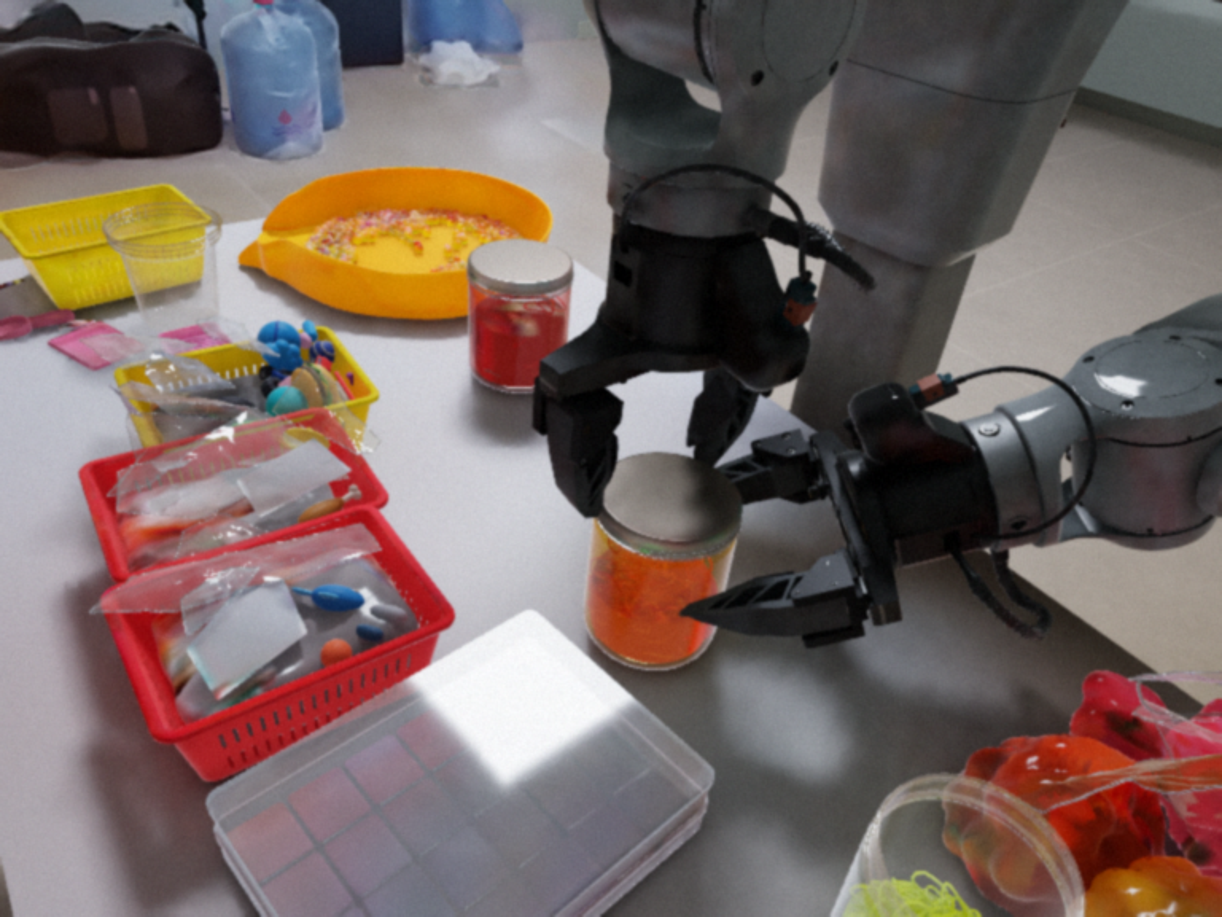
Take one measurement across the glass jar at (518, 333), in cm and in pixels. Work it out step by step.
Physical size ~ 8.1 cm
Edge pixels: (468, 330), (567, 337)
Apparent size = sqrt((567 - 468)**2 + (337 - 330)**2) = 99 px
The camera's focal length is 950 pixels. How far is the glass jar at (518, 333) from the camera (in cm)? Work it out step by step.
Depth = focal length * physical size / apparent size = 950 * 8.1 / 99 = 77.7 cm
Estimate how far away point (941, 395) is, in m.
0.485
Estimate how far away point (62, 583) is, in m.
0.571
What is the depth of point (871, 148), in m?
0.756
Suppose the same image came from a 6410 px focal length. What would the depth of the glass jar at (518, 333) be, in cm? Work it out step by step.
Depth = focal length * physical size / apparent size = 6410 * 8.1 / 99 = 524.5 cm
